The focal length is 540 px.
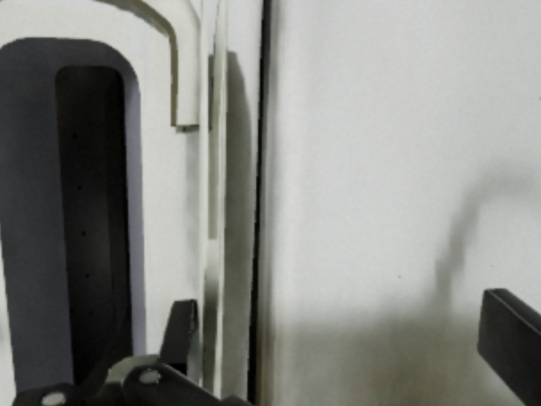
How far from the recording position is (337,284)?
0.277 metres

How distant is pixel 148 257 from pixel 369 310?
0.120 m

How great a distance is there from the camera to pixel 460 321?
29.9 cm

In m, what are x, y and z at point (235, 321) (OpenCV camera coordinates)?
(-0.017, 0.060, 0.265)

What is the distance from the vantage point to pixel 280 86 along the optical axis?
25.2cm

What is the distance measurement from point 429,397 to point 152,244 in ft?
0.608

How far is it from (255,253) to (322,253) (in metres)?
0.056

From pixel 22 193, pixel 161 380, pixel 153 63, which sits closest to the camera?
pixel 161 380

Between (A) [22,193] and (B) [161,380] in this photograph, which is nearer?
(B) [161,380]

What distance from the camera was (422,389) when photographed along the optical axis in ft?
0.999

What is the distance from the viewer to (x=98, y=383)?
789 mm

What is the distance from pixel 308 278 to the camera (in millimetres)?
273

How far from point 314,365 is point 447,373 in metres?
0.082

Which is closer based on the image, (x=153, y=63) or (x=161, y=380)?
(x=161, y=380)

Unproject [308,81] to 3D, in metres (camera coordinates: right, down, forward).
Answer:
(0.017, -0.055, 0.250)

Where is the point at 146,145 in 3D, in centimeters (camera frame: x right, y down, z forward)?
(-5.4, -2.4, 23.4)

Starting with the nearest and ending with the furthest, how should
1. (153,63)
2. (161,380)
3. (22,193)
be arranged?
(161,380), (153,63), (22,193)

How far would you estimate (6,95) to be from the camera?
0.780ft

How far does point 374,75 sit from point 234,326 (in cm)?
13.8

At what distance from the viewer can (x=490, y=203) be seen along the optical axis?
0.938 feet

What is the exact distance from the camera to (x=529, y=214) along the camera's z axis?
29.3cm

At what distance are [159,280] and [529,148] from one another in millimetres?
200
